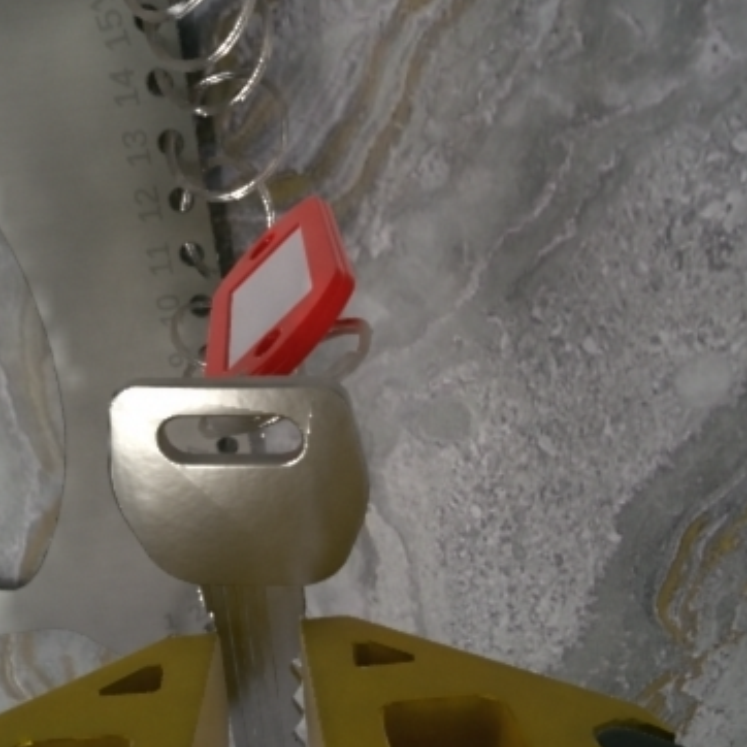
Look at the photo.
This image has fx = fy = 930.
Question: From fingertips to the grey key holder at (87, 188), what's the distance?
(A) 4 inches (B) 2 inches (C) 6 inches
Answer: (A)

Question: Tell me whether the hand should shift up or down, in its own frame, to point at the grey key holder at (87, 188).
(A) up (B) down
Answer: (A)

